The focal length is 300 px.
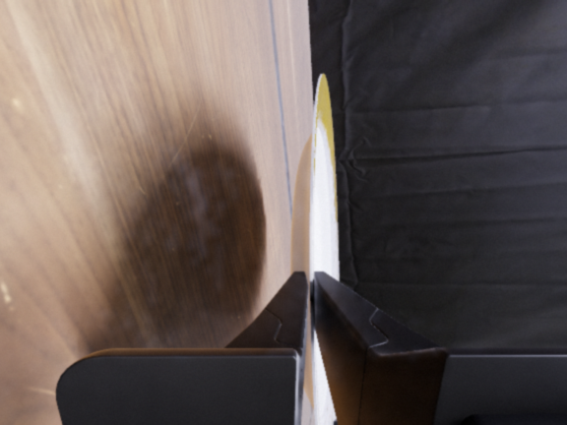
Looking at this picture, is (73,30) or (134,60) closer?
(73,30)

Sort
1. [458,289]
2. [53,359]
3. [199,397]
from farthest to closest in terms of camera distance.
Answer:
[458,289] → [53,359] → [199,397]

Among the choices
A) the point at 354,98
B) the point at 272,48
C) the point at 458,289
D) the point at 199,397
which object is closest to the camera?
the point at 199,397

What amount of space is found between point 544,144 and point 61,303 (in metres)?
0.841

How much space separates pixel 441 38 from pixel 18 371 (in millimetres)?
745

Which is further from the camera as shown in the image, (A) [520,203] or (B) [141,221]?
(A) [520,203]

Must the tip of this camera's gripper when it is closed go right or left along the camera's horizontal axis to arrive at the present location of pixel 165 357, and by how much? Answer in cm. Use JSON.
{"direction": "left", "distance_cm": 2.2}

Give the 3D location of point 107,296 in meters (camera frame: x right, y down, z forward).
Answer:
(-0.096, 0.046, 0.164)

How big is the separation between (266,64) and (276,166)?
137 millimetres

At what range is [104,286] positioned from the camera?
0.162 metres

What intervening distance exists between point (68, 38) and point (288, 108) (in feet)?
1.276

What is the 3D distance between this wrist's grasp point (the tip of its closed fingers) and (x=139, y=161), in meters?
0.135

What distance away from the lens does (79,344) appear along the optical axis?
14.9cm

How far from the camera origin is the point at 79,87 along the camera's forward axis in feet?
0.475

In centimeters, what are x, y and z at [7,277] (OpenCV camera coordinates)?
(-10.9, 2.6, 11.9)

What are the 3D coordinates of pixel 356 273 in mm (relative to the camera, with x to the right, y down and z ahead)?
(225, 185, 906)

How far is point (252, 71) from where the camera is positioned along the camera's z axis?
34.8 centimetres

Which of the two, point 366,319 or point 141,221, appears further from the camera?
point 141,221

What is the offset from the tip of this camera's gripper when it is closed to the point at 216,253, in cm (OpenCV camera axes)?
(-7.1, 1.1, 16.7)

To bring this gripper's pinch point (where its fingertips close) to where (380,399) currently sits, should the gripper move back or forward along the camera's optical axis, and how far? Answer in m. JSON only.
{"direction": "back", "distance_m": 0.058}

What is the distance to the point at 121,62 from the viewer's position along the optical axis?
0.553 feet

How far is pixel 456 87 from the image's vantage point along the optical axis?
2.039 feet

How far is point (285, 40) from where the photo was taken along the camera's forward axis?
47.3 cm

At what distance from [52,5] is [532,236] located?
3.091ft

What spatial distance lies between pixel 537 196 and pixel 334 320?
2.719 feet

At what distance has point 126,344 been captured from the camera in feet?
0.583

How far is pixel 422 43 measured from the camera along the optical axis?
59.4 centimetres
